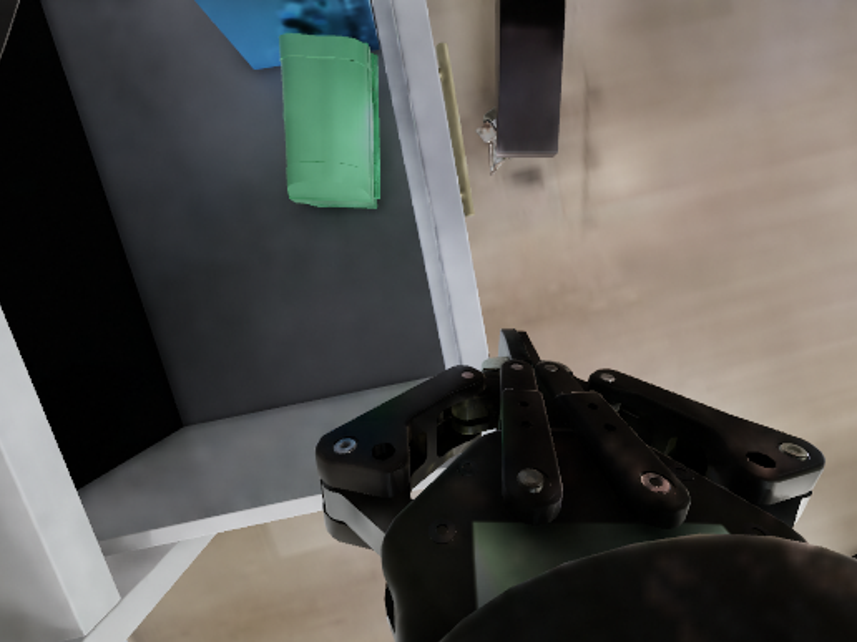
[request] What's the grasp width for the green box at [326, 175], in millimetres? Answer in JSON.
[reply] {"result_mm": 85}
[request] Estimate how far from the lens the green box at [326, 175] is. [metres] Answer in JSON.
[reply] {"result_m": 0.31}
